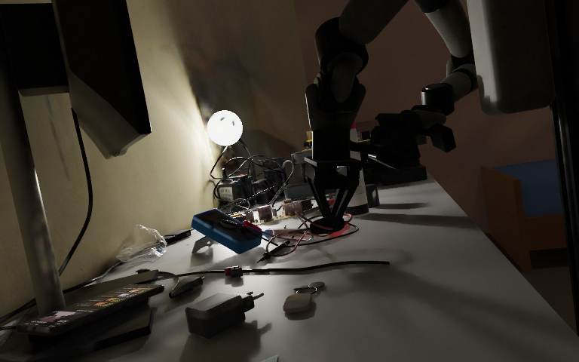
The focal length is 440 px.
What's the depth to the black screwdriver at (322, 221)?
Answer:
66.1 centimetres
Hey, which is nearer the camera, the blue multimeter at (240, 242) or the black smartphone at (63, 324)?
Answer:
The black smartphone
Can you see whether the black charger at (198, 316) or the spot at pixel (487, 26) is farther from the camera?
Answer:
The spot at pixel (487, 26)
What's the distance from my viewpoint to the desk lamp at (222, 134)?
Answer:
140.9 centimetres
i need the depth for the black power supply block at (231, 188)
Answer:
133.9 centimetres
